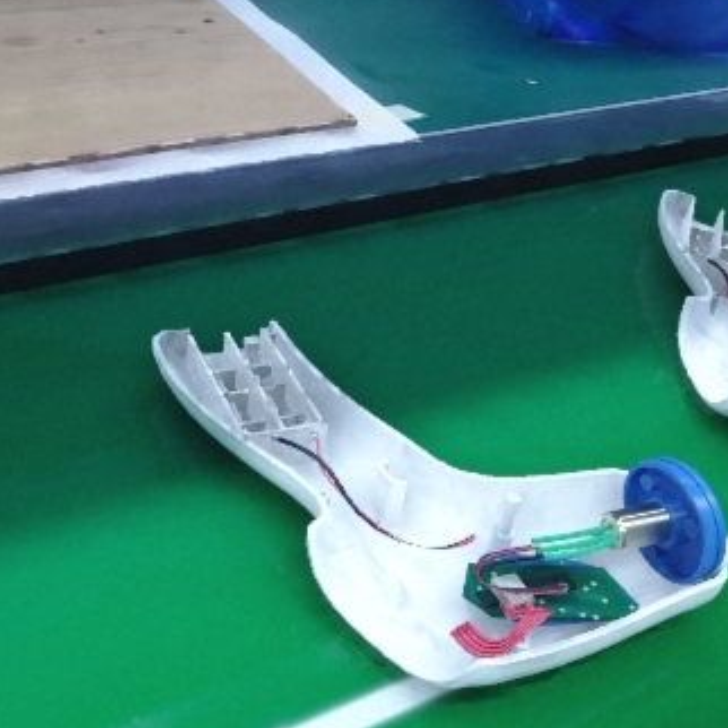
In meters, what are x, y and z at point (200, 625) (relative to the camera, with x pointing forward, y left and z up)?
(0.230, 0.039, -0.061)

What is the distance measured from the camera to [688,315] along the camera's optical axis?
1.101 feet

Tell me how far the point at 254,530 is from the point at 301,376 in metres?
0.05

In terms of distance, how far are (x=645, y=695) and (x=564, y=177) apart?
248 millimetres

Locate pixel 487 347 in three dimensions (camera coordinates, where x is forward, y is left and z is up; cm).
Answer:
(33.0, -4.1, 0.6)

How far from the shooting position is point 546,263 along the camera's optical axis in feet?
1.24

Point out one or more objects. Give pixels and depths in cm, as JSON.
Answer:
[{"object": "white board", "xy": [89, 175], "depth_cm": 35.7}]

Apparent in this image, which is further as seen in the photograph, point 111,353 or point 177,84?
point 177,84

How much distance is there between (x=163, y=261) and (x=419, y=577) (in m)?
0.16

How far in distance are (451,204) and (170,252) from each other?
12.3 centimetres

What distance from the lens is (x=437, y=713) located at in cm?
22.2

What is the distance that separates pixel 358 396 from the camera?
0.989ft

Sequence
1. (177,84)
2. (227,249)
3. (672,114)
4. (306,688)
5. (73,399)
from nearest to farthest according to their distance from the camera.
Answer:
(306,688)
(73,399)
(227,249)
(177,84)
(672,114)

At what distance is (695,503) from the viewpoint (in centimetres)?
23.8

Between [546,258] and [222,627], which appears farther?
[546,258]

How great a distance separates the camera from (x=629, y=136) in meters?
0.45

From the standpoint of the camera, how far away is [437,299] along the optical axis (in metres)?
0.35

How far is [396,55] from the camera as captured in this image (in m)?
0.49
